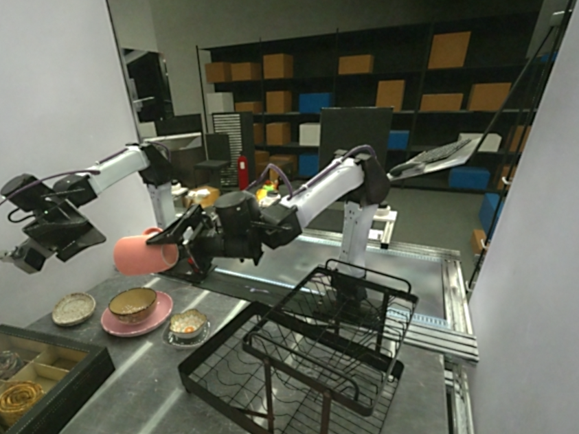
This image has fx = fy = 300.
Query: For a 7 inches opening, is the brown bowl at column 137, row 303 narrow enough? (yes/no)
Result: Yes
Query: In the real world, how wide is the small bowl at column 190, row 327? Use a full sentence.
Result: To grasp the small bowl at column 190, row 327, the gripper must open about 3.9 inches.
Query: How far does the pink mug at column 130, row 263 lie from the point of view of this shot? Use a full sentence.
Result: The z-distance from the camera to the pink mug at column 130, row 263 is 23.1 inches.
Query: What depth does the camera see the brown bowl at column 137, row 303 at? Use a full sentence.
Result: In this image, the depth of the brown bowl at column 137, row 303 is roughly 36.6 inches.
